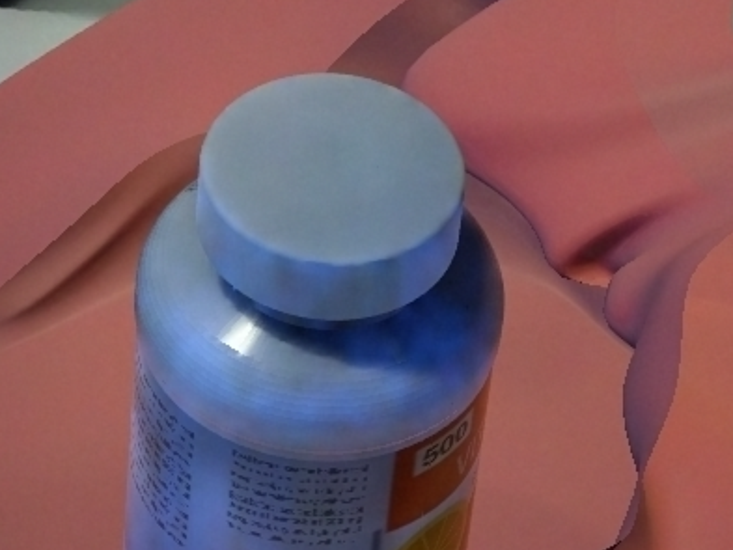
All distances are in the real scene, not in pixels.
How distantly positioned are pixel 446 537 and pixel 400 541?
0.52 inches

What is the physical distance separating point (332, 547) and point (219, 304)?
0.145 ft

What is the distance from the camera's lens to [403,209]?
712mm

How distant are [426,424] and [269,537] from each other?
0.03 metres

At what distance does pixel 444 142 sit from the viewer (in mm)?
722

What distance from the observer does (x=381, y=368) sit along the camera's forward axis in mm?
718

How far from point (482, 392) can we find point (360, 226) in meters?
0.04

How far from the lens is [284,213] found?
0.71 meters

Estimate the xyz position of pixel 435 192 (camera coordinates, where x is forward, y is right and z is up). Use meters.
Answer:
(0.715, 0.010, 0.012)

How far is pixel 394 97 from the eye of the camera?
0.73 metres

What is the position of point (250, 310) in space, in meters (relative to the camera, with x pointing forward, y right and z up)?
(0.721, -0.017, -0.005)

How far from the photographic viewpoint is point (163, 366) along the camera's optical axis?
726 mm

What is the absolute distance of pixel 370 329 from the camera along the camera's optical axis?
72.0cm

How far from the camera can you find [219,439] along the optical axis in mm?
727

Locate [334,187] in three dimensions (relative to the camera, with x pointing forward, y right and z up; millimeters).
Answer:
(714, -5, 13)

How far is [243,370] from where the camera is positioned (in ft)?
2.35

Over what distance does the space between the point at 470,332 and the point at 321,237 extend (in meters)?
0.03
